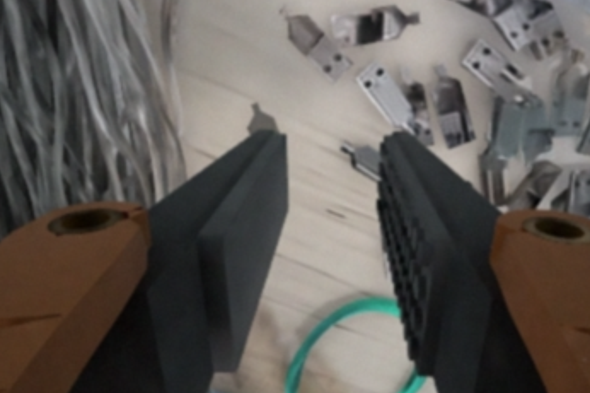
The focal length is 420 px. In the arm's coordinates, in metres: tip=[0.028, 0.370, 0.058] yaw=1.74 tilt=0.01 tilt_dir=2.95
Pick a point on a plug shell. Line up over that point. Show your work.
Plug shell: pixel (529, 0)
Spot straight below the gripper: (335, 121)
Gap right in the picture: about 0.073 m
Gap up in the picture: about 0.047 m
Picture right, in the arm's axes = (cos(yaw), sin(yaw)) = (cos(1.74), sin(1.74)) = (-0.168, 0.986)
Picture up, in the arm's axes = (-sin(yaw), cos(yaw)) = (-0.986, -0.168)
Move = gap right * picture right + gap up * picture up = 0.073 * (-0.168, 0.986) + 0.047 * (-0.986, -0.168) = (-0.059, 0.064) m
Target = tip + move = (0.028, 0.370) + (-0.059, 0.064) = (-0.031, 0.434) m
Length of the move = sqrt((-0.059)^2 + 0.064^2) = 0.087 m
Lined up already (within 0.02 m)? 0.087 >= 0.02, so no
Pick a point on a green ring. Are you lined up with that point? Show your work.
Green ring: pixel (410, 385)
Spot straight below the gripper: (335, 121)
Gap right in the picture: about 0.045 m
Gap up in the picture: about -0.145 m
Picture right, in the arm's axes = (cos(yaw), sin(yaw)) = (cos(1.74), sin(1.74)) = (-0.168, 0.986)
Picture up, in the arm's axes = (-sin(yaw), cos(yaw)) = (-0.986, -0.168)
Move = gap right * picture right + gap up * picture up = 0.045 * (-0.168, 0.986) + (-0.145) * (-0.986, -0.168) = (0.135, 0.069) m
Target = tip + move = (0.028, 0.370) + (0.135, 0.069) = (0.163, 0.439) m
Length of the move = sqrt(0.135^2 + 0.069^2) = 0.152 m
Lined up (within 0.02 m)? 0.152 >= 0.02, so no
